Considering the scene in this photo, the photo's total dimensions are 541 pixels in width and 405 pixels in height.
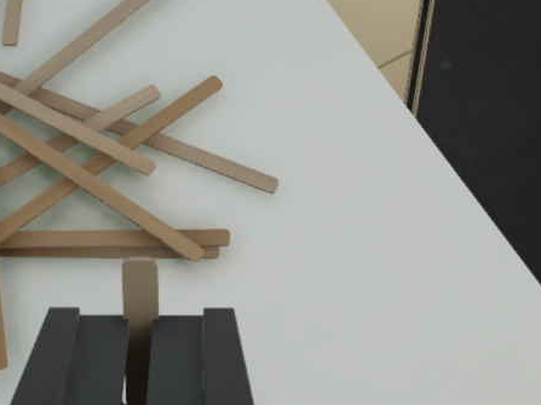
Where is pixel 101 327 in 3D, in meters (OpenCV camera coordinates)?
(-0.025, 0.018, 0.178)

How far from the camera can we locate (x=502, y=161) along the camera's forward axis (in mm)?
824

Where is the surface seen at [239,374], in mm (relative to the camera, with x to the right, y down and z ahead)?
(-4, 24, 165)

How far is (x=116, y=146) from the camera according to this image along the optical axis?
1.252ft

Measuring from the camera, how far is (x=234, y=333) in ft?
0.58

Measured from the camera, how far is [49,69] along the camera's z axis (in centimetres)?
39.5

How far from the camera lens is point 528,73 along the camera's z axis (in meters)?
0.85

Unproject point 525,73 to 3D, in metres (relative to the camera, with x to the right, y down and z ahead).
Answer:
(0.176, -0.089, 0.853)

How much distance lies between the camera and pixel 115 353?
0.562ft

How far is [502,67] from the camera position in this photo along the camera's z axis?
0.85 metres

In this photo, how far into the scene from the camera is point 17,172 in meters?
0.38

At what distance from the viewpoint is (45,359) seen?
6.60 inches
